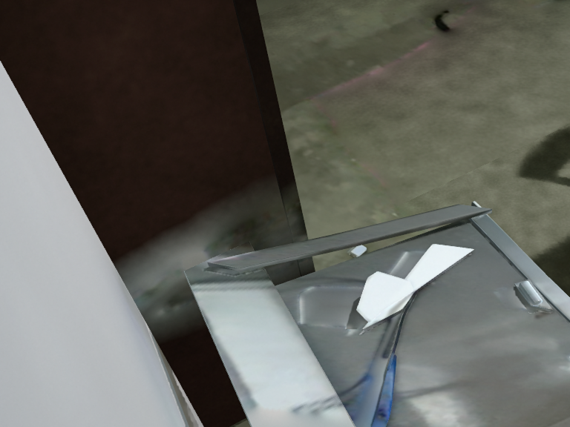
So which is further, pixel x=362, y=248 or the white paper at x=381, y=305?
Pixel x=362, y=248
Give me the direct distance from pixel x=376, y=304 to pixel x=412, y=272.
About 13 cm
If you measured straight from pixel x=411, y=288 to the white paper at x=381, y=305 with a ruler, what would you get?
About 8 cm
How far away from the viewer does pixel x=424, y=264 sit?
About 155 cm
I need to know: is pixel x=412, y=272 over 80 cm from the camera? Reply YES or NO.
YES
